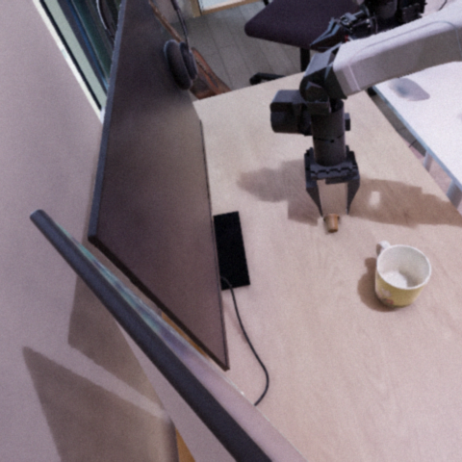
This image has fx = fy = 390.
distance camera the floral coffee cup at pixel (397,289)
It's roughly 0.592 m from the lens.
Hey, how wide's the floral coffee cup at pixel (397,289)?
It's about 0.082 m across.
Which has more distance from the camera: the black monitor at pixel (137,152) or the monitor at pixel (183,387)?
the black monitor
